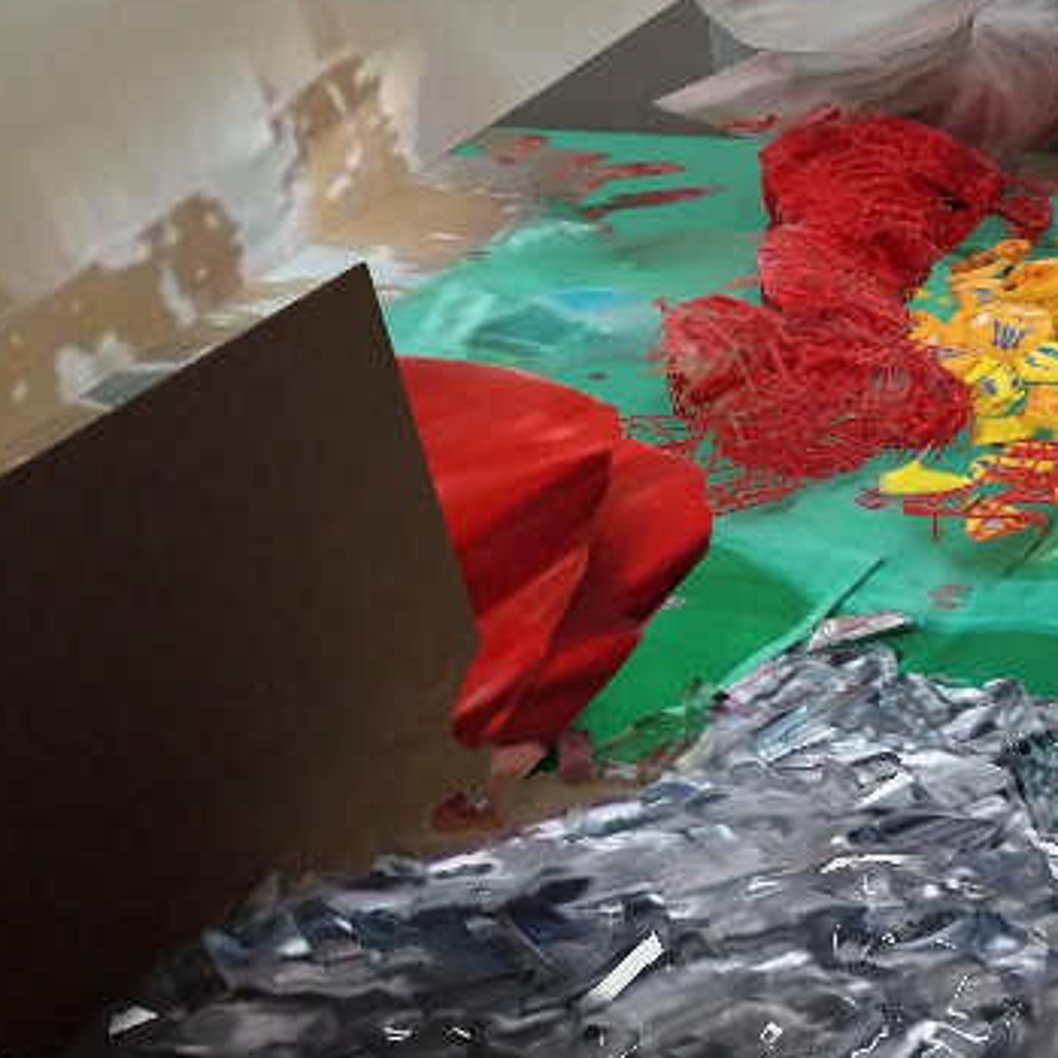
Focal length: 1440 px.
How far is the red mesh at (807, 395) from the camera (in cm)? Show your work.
True span ≈ 11.3 cm
Endpoints: (703, 417), (866, 384)
Span in the image = sqrt((866 - 703)^2 + (417 - 384)^2) = 166 px
Depth = focal length * true span / span in the image = 1440 * 11.3 / 166 = 98.0 cm
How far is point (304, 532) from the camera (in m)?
0.61
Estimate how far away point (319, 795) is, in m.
0.66
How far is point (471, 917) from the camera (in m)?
0.60
